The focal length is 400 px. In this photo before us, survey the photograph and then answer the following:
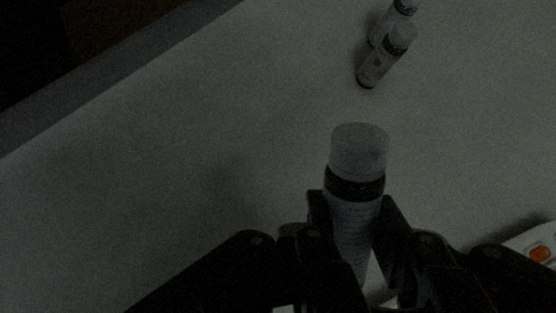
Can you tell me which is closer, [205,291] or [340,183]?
[205,291]

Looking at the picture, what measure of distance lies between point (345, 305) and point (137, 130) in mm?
273

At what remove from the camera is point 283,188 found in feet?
1.104

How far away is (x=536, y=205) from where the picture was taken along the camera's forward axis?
0.404 metres

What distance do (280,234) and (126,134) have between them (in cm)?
22.5

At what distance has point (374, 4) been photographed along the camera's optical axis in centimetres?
46.2

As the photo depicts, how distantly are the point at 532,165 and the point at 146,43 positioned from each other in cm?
41.4

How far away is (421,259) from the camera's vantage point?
0.113 meters

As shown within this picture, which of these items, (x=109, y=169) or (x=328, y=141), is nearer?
(x=109, y=169)

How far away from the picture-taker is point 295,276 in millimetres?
121

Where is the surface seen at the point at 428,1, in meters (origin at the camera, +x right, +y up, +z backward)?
(0.187, 0.193, -0.491)

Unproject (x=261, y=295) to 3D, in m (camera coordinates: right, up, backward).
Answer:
(-0.005, -0.042, -0.119)

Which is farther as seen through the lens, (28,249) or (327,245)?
(28,249)

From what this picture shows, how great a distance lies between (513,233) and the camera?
0.383 m

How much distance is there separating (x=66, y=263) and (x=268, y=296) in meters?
0.209

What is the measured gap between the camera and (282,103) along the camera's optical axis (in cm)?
37.1

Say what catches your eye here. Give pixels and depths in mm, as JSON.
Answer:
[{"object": "small bottle", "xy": [386, 63], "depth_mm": 364}]

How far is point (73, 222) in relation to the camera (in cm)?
28.2
